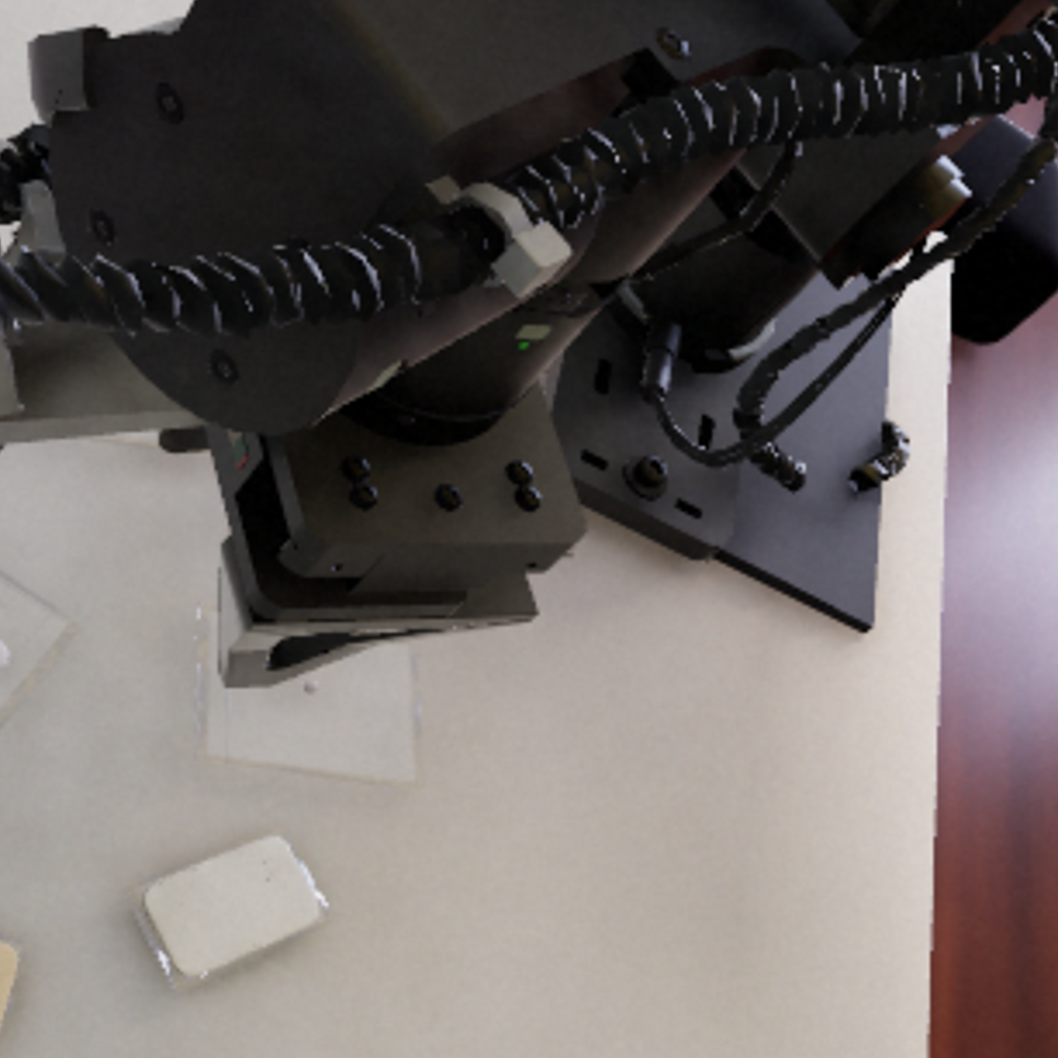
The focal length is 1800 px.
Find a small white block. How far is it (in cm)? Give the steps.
Pixel: (216, 928)
Opposite edges: (149, 942), (307, 868)
Apparent size = √((307 - 149)² + (942 - 868)²) = 174 px
Physical size ≈ 4.4 cm
Depth = focal length · physical size / apparent size = 1800 · 4.4 / 174 = 45.5 cm
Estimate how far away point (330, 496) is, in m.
0.342
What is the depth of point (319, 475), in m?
0.342
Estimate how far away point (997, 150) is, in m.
2.034
